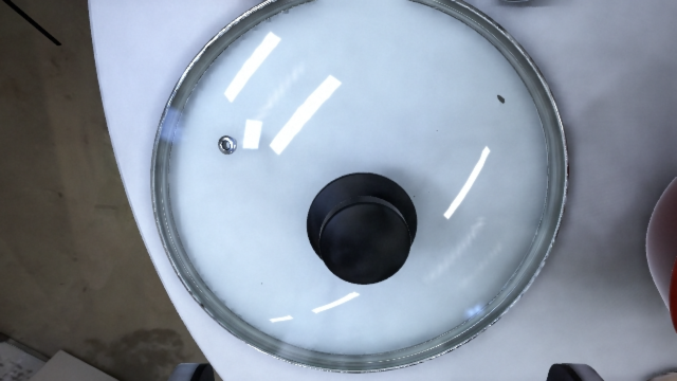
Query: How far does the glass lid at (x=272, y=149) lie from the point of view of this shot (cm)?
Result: 17.4
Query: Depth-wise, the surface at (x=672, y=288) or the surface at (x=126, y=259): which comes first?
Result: surface at (x=672, y=288)
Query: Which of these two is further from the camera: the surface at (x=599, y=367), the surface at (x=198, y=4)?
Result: surface at (x=599, y=367)
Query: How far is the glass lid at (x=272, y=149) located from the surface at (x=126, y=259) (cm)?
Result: 110.4
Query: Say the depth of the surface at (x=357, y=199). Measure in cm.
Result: 15.9
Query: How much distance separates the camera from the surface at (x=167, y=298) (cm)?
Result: 109.6
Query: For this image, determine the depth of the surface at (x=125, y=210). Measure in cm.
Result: 99.8
